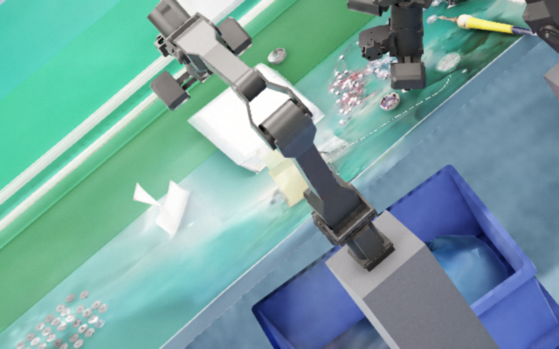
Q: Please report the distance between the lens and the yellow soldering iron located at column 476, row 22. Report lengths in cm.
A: Approx. 370 cm
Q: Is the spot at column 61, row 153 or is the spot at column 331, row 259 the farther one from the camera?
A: The spot at column 61, row 153
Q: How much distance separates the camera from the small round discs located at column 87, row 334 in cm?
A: Approx. 370 cm
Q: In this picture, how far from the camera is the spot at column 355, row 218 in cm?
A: Approx. 338 cm
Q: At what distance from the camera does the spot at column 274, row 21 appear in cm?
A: Approx. 408 cm
